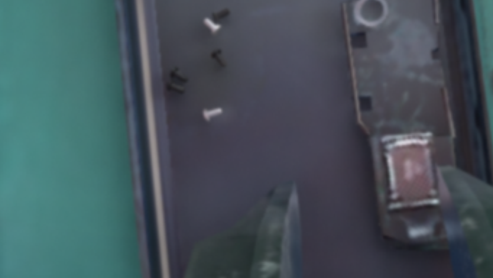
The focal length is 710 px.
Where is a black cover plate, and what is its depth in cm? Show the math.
Location: (406, 145)
Edges: (351, 90), (443, 80)
Span in pixels = sqrt((443 - 351)^2 + (90 - 80)^2) = 93 px
Real span: about 2.0 cm
Depth = focal length * real span / span in pixels = 710 * 2.0 / 93 = 15.3 cm
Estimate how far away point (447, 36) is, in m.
0.156
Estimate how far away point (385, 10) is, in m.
0.154
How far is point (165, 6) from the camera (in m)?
0.162
